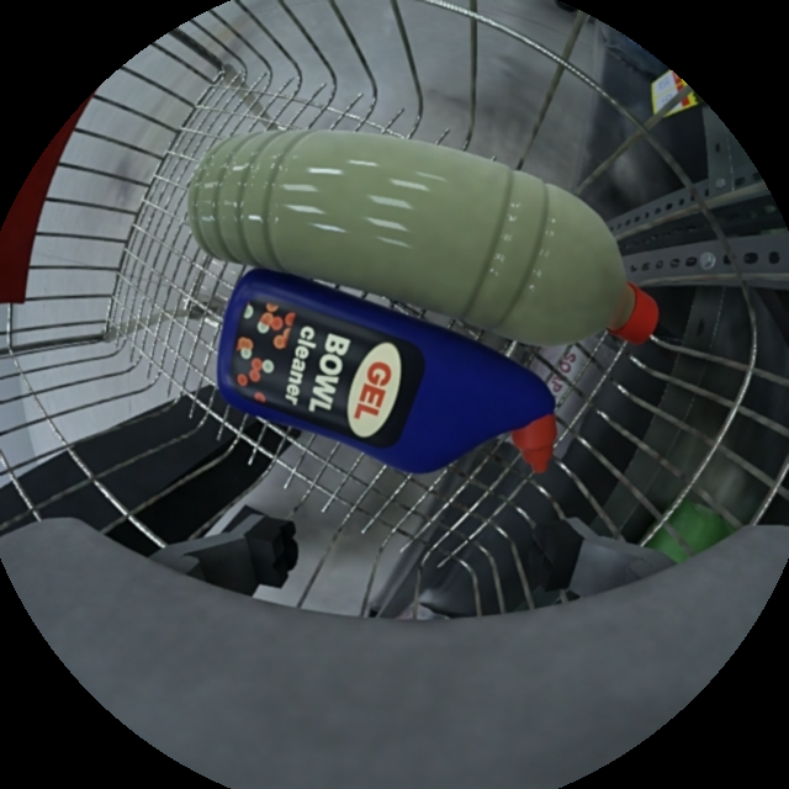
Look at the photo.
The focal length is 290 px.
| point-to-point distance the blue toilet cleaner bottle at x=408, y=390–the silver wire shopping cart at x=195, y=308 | 65 cm |
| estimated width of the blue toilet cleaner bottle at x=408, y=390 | 8 cm |
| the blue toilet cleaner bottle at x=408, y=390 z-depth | 14 cm |
